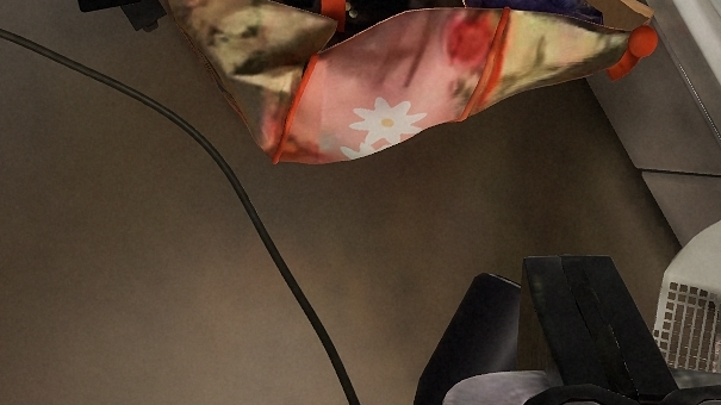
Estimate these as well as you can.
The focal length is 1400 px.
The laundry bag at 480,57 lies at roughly 4.7 ft from the camera.
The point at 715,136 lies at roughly 4.9 ft from the camera.
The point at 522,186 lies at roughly 6.0 ft from the camera.
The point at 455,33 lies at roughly 4.6 ft from the camera.
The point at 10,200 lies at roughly 5.5 ft from the camera.
